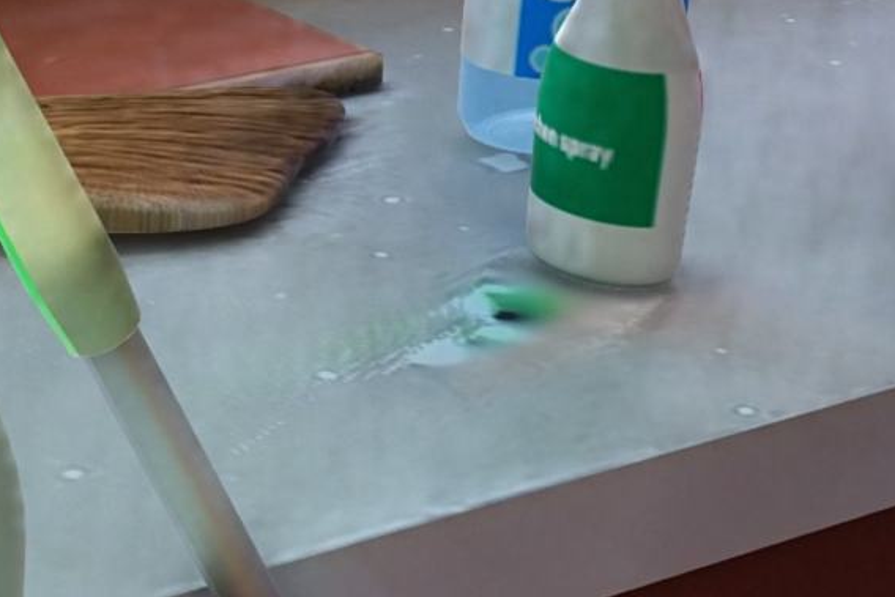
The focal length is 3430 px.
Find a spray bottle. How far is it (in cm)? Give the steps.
Position in the image: (632, 19)
Endpoints: (534, 119), (701, 133)
Apparent size = sqrt((701 - 534)**2 + (133 - 119)**2) = 168 px
Actual size ~ 6.9 cm
Distance = focal length * actual size / apparent size = 3430 * 6.9 / 168 = 140.9 cm
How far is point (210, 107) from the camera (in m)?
1.52
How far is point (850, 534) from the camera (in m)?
1.37
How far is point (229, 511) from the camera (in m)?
1.10
